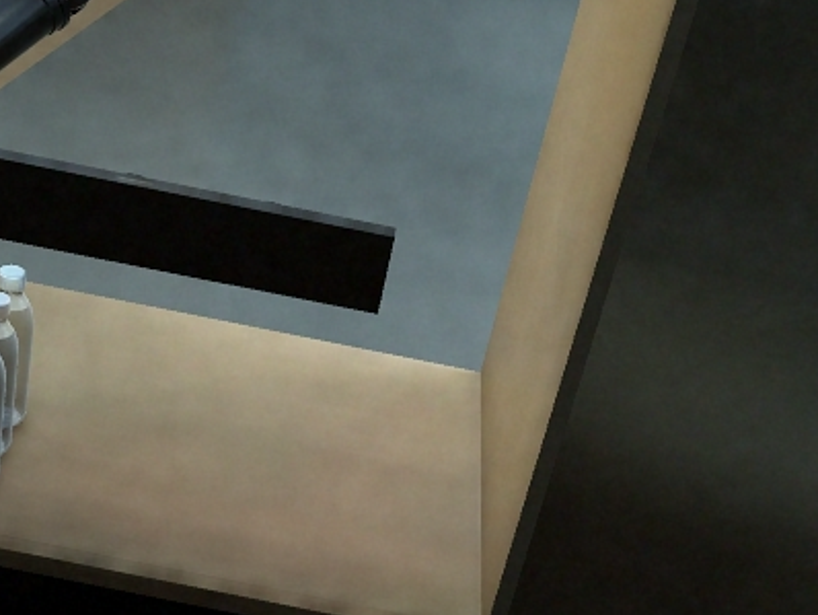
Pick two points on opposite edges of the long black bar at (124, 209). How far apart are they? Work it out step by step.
True size: about 8.7 cm
Opposite edges: (114, 260), (132, 173)
Size in the image = sqrt((132 - 114)^2 + (260 - 173)^2) = 89 px
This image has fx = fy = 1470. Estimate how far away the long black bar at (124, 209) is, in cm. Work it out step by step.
Depth = focal length * true size / size in the image = 1470 * 8.7 / 89 = 143.7 cm
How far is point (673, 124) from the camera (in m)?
1.881
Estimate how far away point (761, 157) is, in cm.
189.2
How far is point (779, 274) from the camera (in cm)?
196.9
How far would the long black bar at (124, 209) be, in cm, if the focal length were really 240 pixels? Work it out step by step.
Depth = focal length * true size / size in the image = 240 * 8.7 / 89 = 23.5 cm
